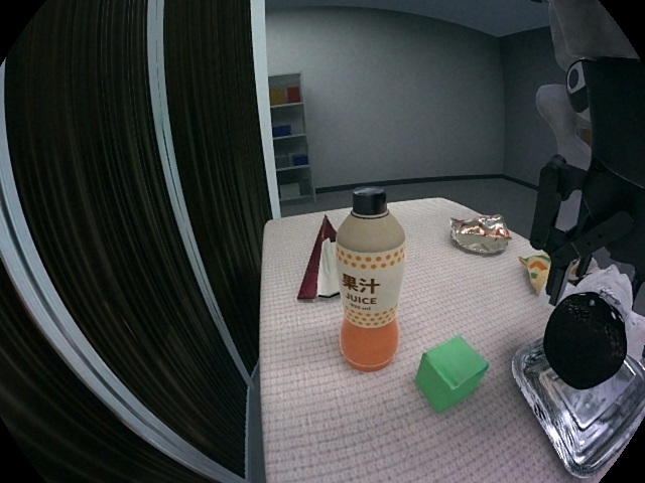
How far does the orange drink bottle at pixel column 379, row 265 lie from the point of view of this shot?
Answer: The depth is 19.2cm.
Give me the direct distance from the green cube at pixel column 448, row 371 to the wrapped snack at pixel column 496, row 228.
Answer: About 40.1cm apart.
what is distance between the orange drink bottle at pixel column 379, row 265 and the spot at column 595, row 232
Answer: ~15.4cm
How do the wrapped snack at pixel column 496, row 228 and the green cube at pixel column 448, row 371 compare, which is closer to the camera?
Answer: That would be the green cube.
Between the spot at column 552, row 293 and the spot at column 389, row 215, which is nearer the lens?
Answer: It's the spot at column 552, row 293.
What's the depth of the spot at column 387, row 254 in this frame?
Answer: I'd estimate 19.0cm.
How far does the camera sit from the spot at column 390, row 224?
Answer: 19.3cm, roughly.
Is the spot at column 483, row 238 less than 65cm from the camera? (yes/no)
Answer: yes
